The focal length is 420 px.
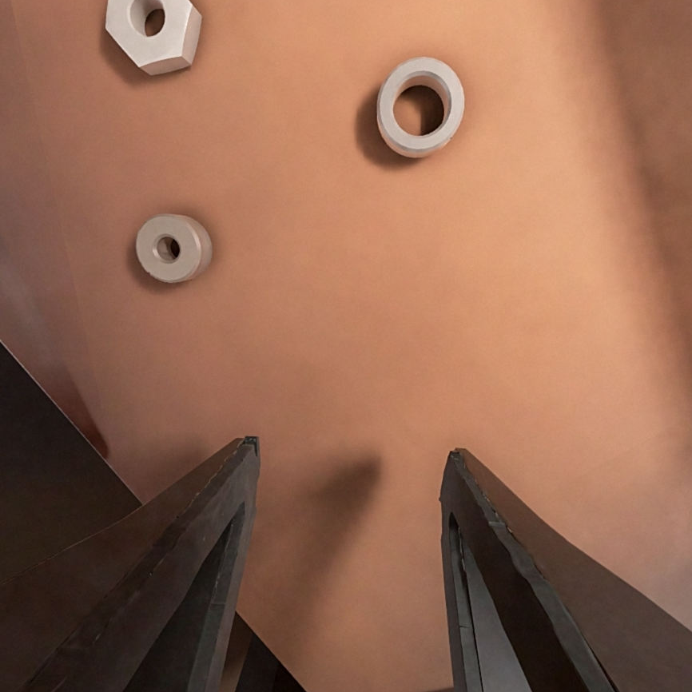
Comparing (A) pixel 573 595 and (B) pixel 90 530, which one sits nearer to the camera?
(A) pixel 573 595

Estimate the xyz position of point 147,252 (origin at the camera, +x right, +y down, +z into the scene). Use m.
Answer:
(-0.050, -0.024, 0.106)

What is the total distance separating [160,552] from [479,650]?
0.188ft

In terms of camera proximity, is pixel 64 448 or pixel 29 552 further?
pixel 29 552

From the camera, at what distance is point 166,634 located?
0.246 feet

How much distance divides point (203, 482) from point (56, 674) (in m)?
0.036

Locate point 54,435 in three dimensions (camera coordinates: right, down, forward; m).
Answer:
(-0.700, 0.216, 1.024)

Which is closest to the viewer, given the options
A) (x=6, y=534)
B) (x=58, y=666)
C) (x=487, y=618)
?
(x=58, y=666)

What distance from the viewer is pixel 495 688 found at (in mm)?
70

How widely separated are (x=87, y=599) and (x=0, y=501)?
4.565 feet

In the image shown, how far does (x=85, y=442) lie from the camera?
1.023 m

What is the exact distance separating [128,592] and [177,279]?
77 millimetres

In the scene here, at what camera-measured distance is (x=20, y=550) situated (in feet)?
3.677

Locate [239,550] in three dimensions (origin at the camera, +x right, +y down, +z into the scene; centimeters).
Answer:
(-2.1, 4.1, 8.5)

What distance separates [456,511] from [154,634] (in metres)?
0.053

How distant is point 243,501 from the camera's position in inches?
3.38

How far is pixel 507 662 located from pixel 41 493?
131.0 cm

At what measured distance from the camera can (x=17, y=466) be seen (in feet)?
3.457

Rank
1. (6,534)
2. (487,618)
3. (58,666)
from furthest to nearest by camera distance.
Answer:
(6,534), (487,618), (58,666)

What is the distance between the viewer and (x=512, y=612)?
0.172ft

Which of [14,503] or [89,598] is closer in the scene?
[89,598]

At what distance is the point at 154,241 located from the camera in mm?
105

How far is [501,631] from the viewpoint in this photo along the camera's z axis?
0.075 meters
